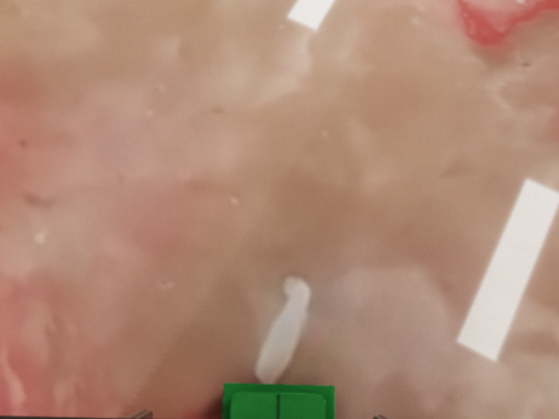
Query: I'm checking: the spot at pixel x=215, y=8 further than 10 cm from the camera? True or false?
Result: true
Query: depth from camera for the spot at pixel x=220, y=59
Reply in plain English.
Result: Looking through the camera, the spot at pixel x=220, y=59 is about 22.5 cm away.
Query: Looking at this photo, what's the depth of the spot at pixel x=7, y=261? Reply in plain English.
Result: The spot at pixel x=7, y=261 is at a depth of 19.6 cm.
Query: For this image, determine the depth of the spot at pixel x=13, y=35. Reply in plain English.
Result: The spot at pixel x=13, y=35 lies at roughly 23.1 cm from the camera.
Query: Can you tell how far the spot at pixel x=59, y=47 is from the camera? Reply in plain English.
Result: In camera coordinates, the spot at pixel x=59, y=47 has a depth of 22.8 cm.
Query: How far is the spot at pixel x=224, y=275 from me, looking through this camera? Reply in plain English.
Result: In this image, the depth of the spot at pixel x=224, y=275 is roughly 19.3 cm.
